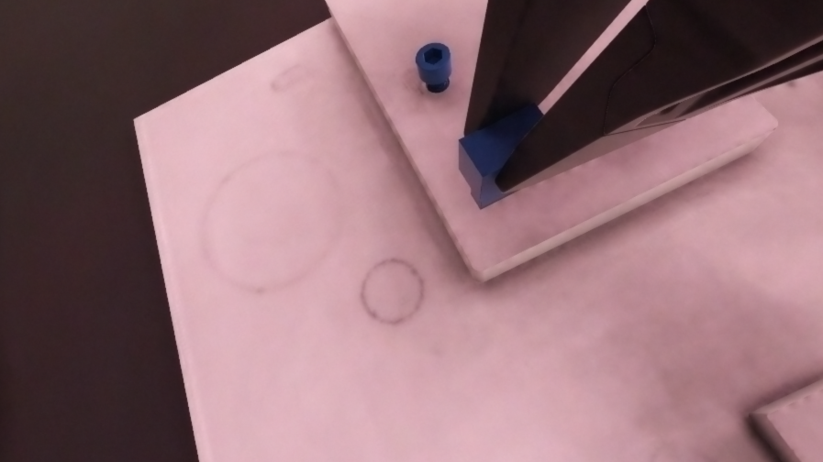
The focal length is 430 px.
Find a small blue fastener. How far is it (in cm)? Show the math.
Position in the image: (429, 60)
Edges: (431, 43), (437, 92)
Apparent size = √((437 - 431)² + (92 - 43)²) = 49 px
Real size ≈ 1.8 cm
Depth = focal length × real size / apparent size = 430 × 1.8 / 49 = 15.8 cm
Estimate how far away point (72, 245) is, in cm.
20.1
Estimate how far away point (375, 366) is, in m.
0.145
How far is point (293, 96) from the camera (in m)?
0.198
